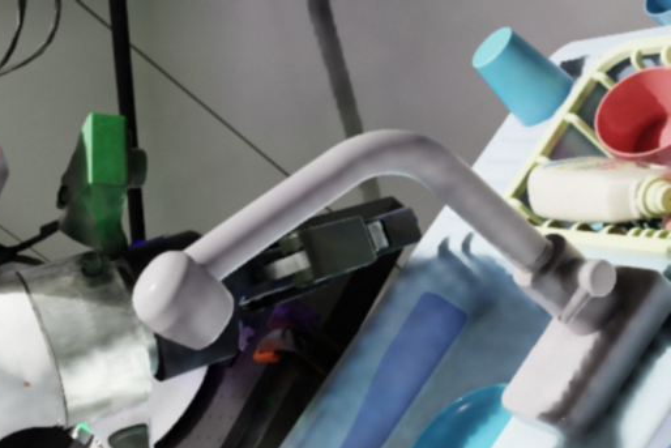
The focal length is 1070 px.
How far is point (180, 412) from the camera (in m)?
1.129
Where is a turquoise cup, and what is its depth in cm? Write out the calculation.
Position in the image: (507, 62)
Edges: (480, 45), (557, 110)
Size in pixels = √((557 − 480)² + (110 − 45)²) = 101 px
Physical size ≈ 6.2 cm
Distance from the camera = focal length × physical size ÷ size in pixels = 1070 × 6.2 ÷ 101 = 65.7 cm
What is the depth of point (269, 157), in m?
2.101
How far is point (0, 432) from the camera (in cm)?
55.0
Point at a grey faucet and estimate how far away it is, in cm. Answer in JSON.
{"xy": [625, 298], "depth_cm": 47.5}
